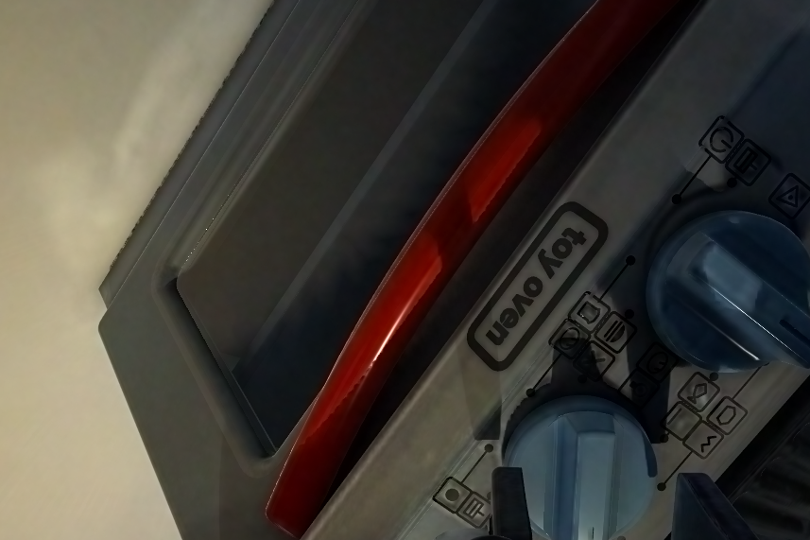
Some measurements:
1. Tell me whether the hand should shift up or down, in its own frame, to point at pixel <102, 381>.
Down.
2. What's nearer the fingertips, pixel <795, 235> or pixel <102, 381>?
Pixel <795, 235>.
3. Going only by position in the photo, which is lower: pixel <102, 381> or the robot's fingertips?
The robot's fingertips.
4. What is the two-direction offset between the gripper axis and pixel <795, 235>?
Right by 0.048 m, up by 0.063 m.
